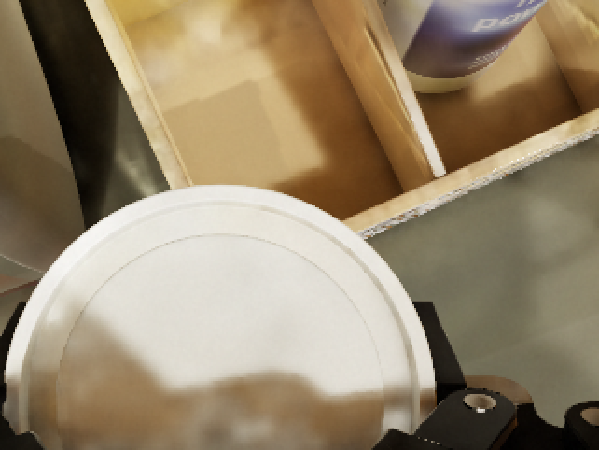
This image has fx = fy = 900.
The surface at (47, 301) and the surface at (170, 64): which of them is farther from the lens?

The surface at (170, 64).

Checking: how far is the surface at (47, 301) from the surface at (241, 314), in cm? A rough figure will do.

3 centimetres.

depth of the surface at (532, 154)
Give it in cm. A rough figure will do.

36 centimetres.

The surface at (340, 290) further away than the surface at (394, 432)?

Yes.

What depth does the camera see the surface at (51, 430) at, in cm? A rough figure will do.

16 centimetres.

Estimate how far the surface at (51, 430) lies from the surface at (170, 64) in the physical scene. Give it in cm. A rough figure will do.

30 centimetres.

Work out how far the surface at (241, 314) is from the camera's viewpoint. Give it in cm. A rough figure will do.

16 centimetres.

